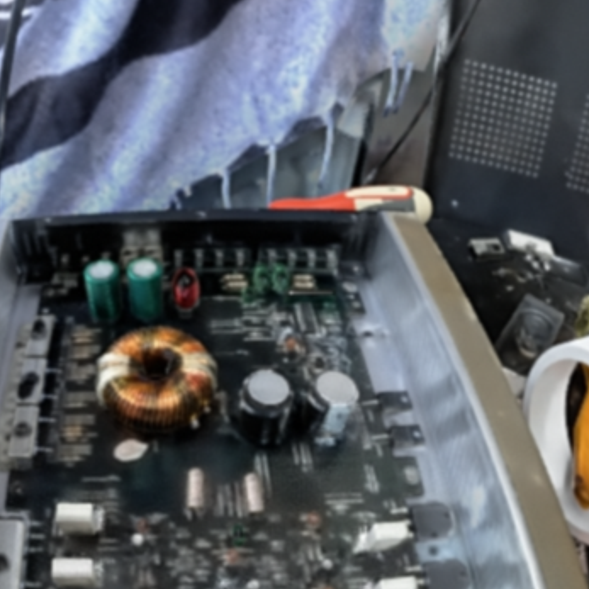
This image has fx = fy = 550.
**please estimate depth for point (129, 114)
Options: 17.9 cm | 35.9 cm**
35.9 cm

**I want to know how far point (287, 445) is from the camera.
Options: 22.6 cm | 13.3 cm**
22.6 cm

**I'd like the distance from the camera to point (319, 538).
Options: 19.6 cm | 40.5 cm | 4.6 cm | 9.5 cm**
19.6 cm

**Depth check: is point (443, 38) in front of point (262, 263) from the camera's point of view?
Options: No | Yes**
No

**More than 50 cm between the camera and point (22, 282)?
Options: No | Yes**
No

